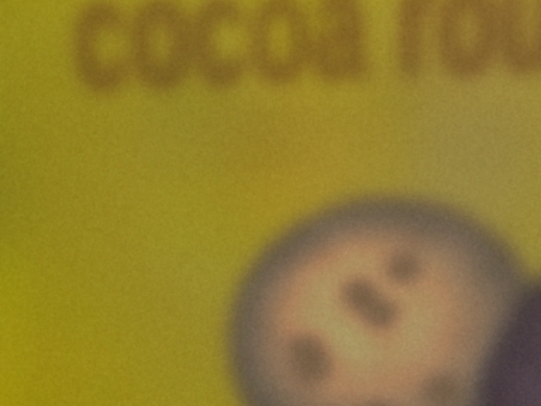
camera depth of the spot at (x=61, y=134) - 3 inches
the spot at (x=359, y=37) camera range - 3 inches
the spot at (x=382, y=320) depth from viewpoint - 3 inches
